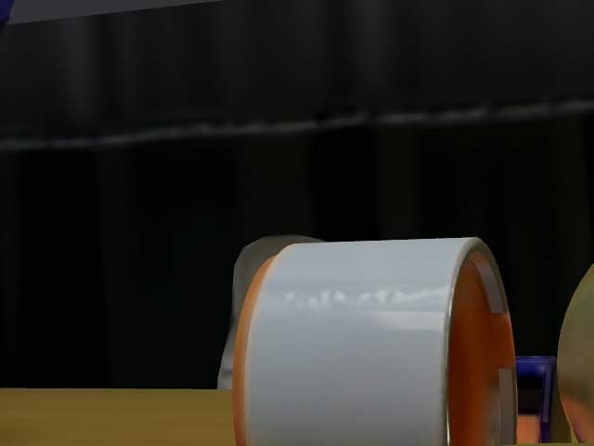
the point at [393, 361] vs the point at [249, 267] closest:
the point at [393, 361]
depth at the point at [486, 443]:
14.5 inches
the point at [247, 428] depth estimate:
12.6 inches
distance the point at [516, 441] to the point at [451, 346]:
1.3 inches
